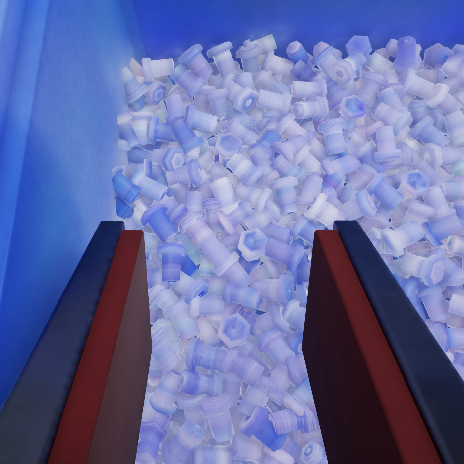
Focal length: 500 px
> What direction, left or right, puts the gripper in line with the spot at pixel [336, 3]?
Right
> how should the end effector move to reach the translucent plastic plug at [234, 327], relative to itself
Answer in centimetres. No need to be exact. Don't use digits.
Zero centimetres right, two centimetres down, one centimetre forward
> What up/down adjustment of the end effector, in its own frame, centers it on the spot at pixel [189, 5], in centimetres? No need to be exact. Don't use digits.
Four centimetres up
